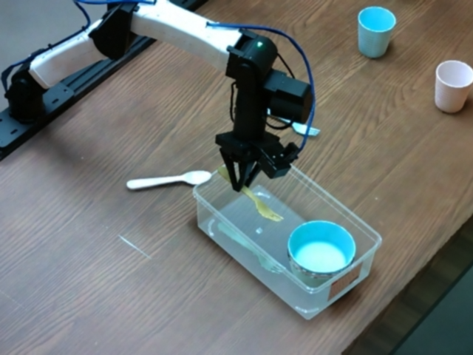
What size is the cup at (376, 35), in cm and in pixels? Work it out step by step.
Real size ≈ 10.1 cm
Opposite edges: (376, 7), (376, 56)
Apparent size = 56 − 7 = 49 px
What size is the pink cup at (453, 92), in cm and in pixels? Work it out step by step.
Real size ≈ 10.1 cm
Opposite edges: (452, 112), (456, 61)
Apparent size = √((456 − 452)² + (112 − 61)²) = 51 px
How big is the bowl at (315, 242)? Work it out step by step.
Real size ≈ 11.8 cm
Opposite edges: (288, 248), (355, 248)
Apparent size = 355 − 288 = 67 px
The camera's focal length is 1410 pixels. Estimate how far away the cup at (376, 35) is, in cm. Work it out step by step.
Distance = focal length × real size ÷ apparent size = 1410 × 10.1 ÷ 49 = 290.6 cm
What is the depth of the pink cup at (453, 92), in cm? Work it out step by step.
Distance = focal length × real size ÷ apparent size = 1410 × 10.1 ÷ 51 = 279.2 cm
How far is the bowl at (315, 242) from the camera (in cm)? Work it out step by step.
Distance = focal length × real size ÷ apparent size = 1410 × 11.8 ÷ 67 = 248.3 cm
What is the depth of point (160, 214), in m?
2.589
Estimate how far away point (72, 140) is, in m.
2.698
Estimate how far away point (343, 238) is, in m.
2.513
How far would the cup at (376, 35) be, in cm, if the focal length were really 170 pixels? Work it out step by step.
Distance = focal length × real size ÷ apparent size = 170 × 10.1 ÷ 49 = 35.0 cm
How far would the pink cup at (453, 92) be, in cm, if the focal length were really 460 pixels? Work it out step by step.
Distance = focal length × real size ÷ apparent size = 460 × 10.1 ÷ 51 = 91.1 cm
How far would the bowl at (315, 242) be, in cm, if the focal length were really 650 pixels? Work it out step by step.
Distance = focal length × real size ÷ apparent size = 650 × 11.8 ÷ 67 = 114.5 cm
